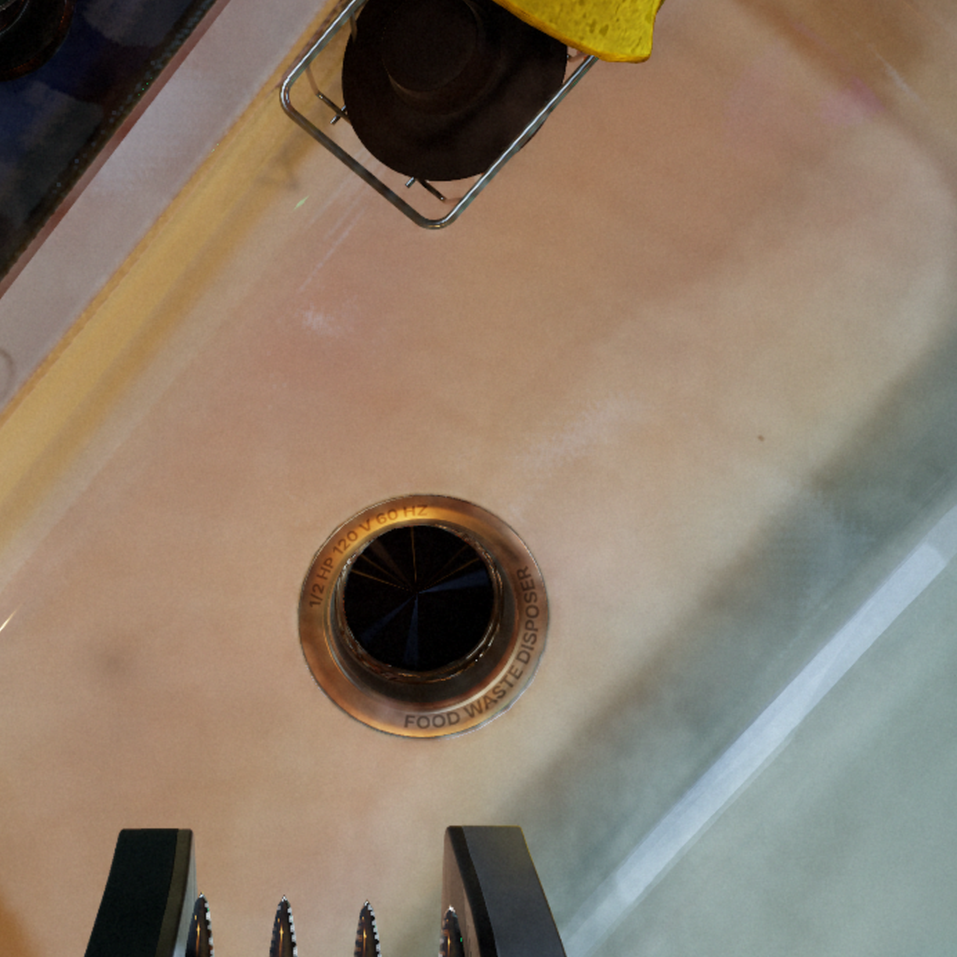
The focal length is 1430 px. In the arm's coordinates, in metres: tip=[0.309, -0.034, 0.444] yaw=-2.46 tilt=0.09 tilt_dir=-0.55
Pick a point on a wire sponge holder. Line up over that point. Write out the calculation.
Wire sponge holder: at (416, 219)
Spot straight below the gripper: (333, 410)
Gap right in the picture: about 0.027 m
Gap up in the picture: about 0.078 m
Picture right, in the arm's axes = (cos(yaw), sin(yaw)) = (cos(-2.46), sin(-2.46)) = (-0.777, -0.630)
Picture up, in the arm's axes = (-sin(yaw), cos(yaw)) = (0.630, -0.777)
Move = gap right * picture right + gap up * picture up = 0.027 * (-0.777, -0.630) + 0.078 * (0.630, -0.777) = (0.028, -0.078) m
Goal = tip + move = (0.309, -0.034) + (0.028, -0.078) = (0.337, -0.112) m
Length of the move = sqrt(0.028^2 + (-0.078)^2) = 0.083 m
Lined up to begin with (within 0.02 m)? 0.083 >= 0.02, so no
